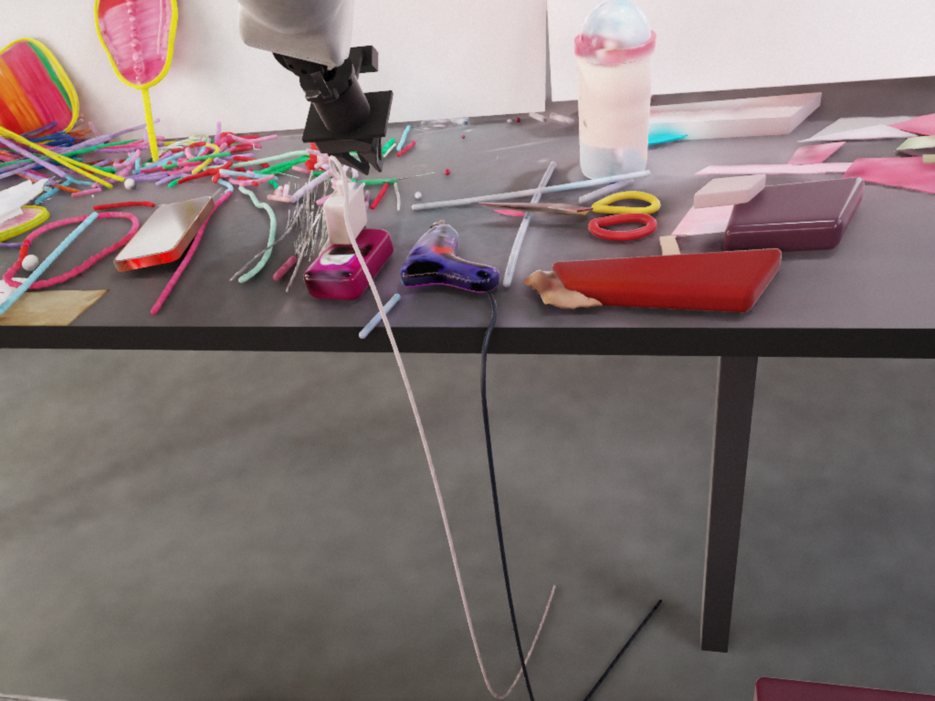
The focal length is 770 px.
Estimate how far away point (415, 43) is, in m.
1.163
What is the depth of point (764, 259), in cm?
71.9
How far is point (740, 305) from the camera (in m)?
0.688
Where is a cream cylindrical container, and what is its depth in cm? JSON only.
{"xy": [626, 111], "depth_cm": 89.6}
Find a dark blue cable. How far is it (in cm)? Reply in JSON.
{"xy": [481, 369], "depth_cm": 70.9}
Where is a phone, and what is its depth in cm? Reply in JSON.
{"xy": [174, 224], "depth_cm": 98.5}
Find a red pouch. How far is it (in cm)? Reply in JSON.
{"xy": [636, 286], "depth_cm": 71.8}
